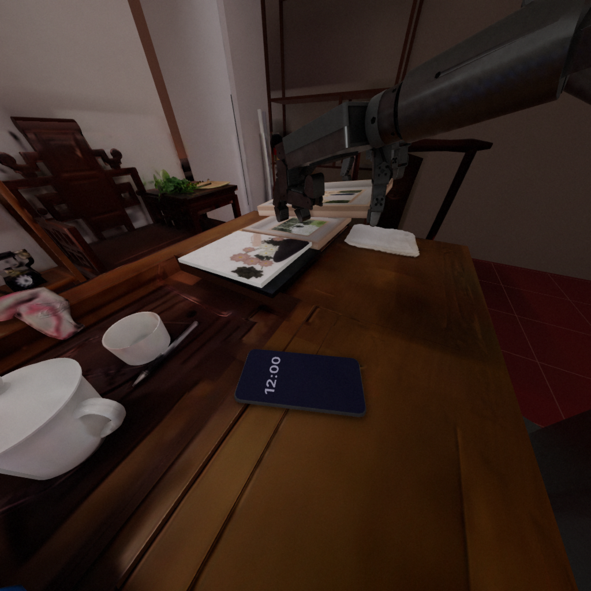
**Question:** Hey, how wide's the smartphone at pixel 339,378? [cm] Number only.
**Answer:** 6.9

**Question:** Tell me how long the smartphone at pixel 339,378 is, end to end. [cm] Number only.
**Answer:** 15.1

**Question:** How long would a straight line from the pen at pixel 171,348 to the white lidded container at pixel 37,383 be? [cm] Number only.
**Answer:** 15.8

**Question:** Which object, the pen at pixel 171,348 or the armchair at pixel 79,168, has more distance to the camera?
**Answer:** armchair

